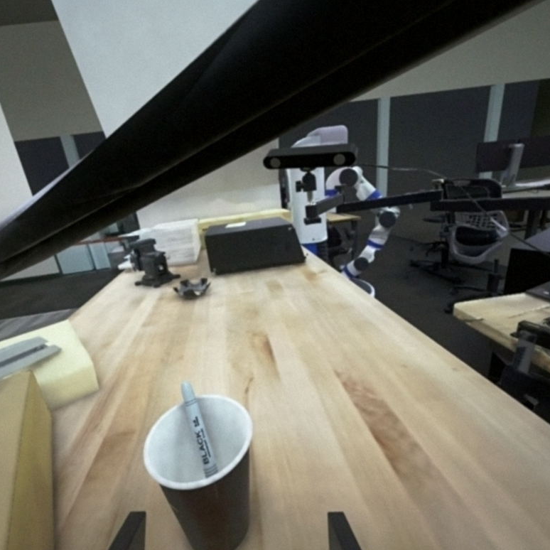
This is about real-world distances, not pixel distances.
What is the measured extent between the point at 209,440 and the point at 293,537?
0.107m

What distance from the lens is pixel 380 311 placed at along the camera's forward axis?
63.7 cm

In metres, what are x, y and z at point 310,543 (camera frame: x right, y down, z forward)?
(0.028, 0.231, 0.242)

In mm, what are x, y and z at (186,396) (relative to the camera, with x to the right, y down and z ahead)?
(-84, 113, 250)

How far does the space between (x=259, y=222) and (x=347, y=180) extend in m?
0.947

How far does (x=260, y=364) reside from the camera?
0.481 metres

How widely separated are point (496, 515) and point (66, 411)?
0.532m

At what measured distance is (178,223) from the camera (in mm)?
1437

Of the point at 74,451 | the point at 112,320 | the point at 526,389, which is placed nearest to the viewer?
the point at 74,451

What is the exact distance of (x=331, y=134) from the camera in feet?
5.500

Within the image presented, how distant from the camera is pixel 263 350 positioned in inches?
20.54

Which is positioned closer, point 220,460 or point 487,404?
point 220,460

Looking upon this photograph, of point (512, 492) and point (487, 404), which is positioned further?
point (487, 404)

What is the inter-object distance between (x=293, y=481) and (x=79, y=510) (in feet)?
0.734

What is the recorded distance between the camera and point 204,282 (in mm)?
862

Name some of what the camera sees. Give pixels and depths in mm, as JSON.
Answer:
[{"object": "black stand", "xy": [143, 259], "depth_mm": 958}, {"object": "marker pen", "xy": [203, 443], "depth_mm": 243}, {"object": "black box", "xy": [224, 249], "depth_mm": 955}]

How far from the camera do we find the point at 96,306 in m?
0.801

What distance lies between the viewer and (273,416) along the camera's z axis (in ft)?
1.228
